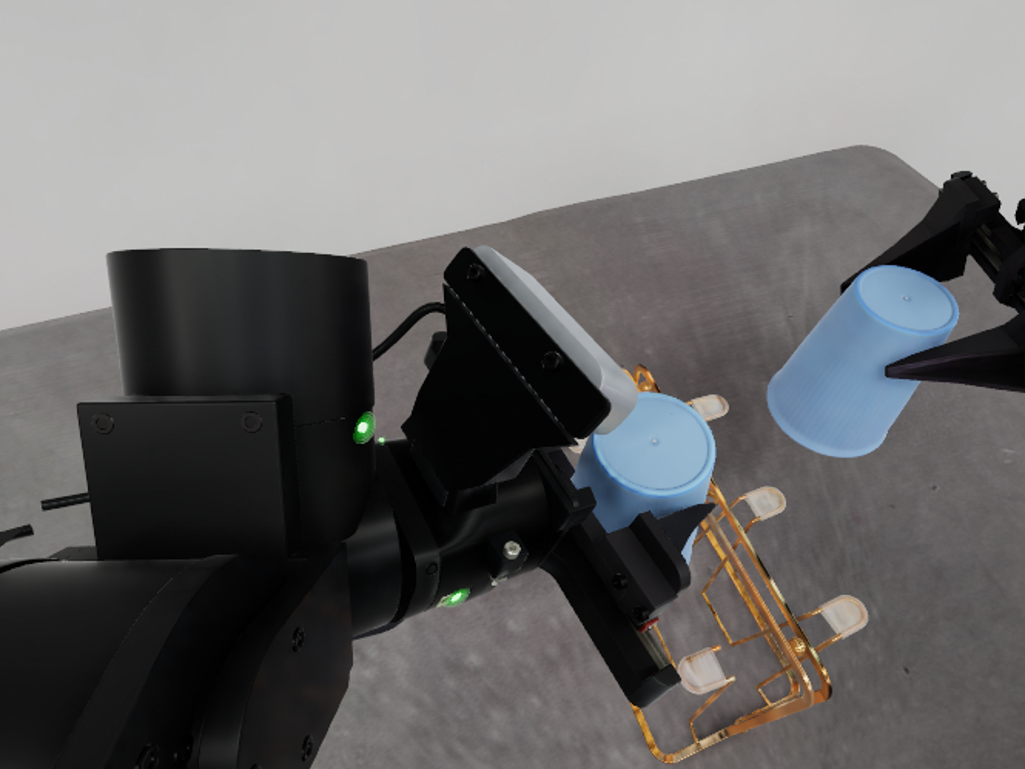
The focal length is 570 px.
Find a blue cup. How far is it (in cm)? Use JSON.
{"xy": [823, 396], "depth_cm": 35.9}
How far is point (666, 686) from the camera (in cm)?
17.7
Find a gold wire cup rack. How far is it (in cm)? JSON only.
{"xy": [703, 669], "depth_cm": 32.1}
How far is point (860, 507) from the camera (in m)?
0.539
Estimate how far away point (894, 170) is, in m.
0.879
